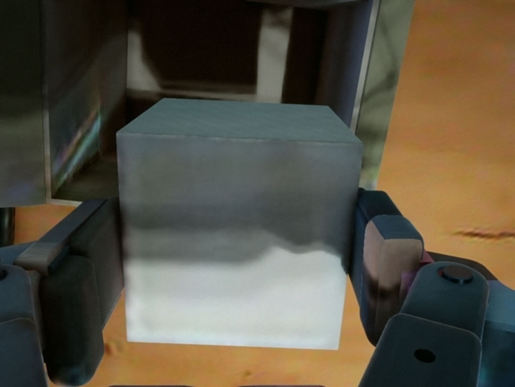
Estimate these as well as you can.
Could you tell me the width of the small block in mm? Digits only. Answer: 58
